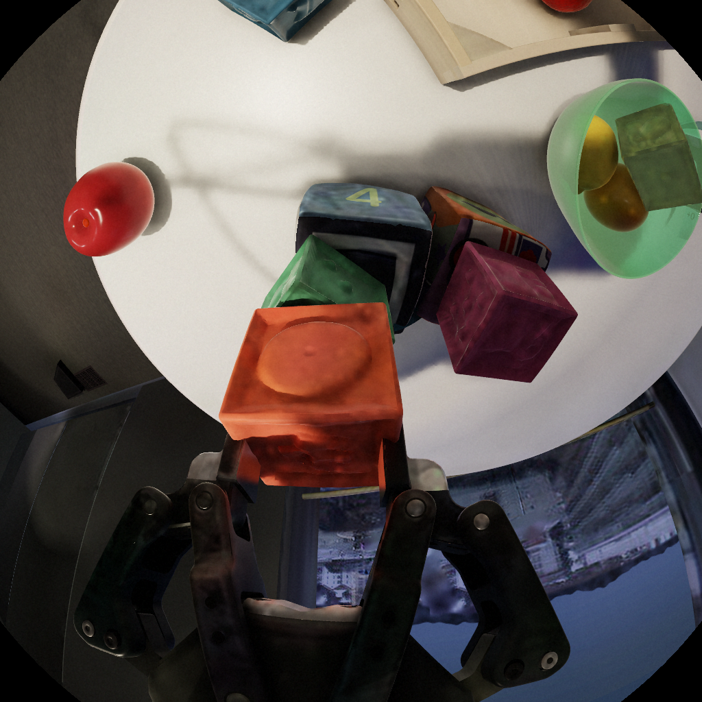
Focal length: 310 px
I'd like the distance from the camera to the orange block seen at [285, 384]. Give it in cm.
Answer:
9
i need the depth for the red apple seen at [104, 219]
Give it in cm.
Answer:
15
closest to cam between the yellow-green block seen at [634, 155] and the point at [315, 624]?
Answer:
point at [315, 624]
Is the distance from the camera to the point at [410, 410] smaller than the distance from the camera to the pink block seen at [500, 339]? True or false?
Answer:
False
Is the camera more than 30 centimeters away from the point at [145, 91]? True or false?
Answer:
False
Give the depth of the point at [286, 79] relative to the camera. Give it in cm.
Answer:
15
